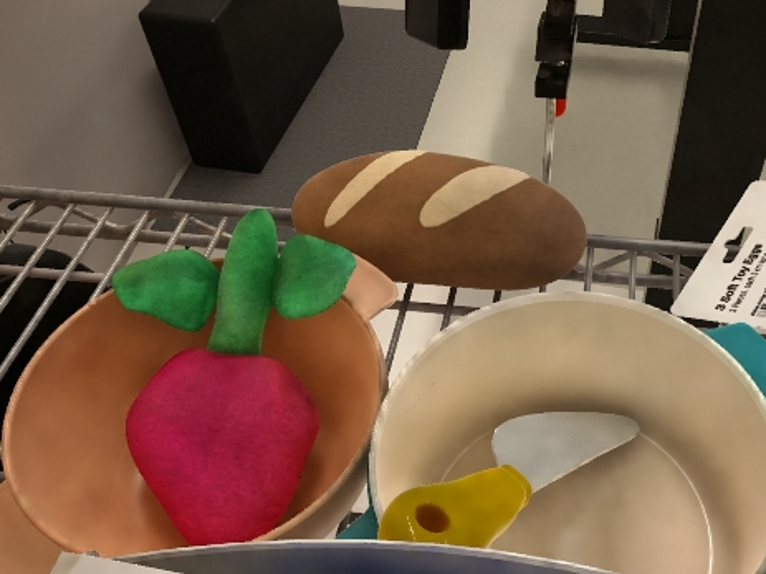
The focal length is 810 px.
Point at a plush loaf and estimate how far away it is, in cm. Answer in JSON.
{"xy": [464, 232], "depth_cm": 33.4}
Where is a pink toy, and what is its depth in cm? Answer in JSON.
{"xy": [189, 439], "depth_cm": 26.3}
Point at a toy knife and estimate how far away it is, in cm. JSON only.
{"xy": [513, 482], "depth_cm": 24.2}
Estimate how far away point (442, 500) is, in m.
0.220
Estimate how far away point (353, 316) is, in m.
0.296
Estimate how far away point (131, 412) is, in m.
0.274
